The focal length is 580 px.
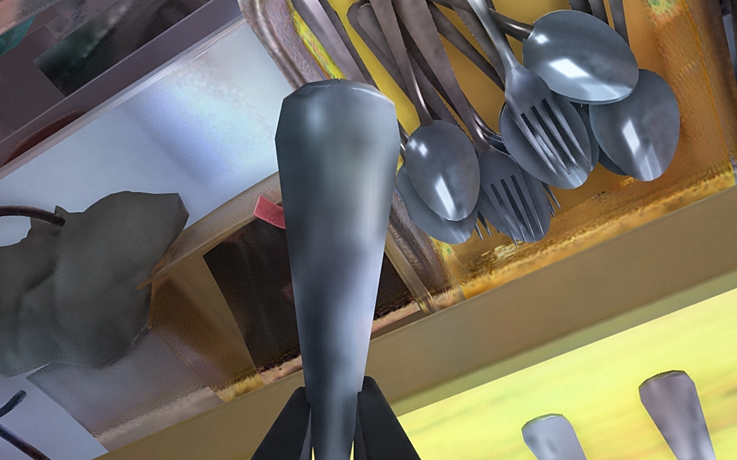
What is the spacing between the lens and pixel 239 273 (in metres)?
0.390

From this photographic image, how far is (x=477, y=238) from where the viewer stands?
434mm

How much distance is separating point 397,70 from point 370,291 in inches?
11.13

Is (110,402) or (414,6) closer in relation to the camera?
(414,6)

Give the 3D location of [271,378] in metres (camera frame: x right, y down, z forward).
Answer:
(-0.075, 0.114, 0.450)

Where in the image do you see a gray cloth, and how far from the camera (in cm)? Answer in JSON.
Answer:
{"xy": [70, 295], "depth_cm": 39.7}

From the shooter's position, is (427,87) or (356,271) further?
(427,87)

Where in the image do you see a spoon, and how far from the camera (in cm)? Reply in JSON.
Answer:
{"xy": [450, 159], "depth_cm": 37.7}

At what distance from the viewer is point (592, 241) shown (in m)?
0.411

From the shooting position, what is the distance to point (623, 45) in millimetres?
321

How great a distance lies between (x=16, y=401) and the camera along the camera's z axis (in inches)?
18.63

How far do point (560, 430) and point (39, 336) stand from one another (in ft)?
1.188

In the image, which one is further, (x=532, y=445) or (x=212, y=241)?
(x=212, y=241)

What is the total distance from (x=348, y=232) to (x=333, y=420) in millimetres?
39

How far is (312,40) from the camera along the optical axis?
1.110 ft

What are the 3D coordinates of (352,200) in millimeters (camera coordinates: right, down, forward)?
(-2, -4, 82)

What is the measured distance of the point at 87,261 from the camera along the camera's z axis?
410 millimetres

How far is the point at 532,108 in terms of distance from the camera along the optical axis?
352 millimetres
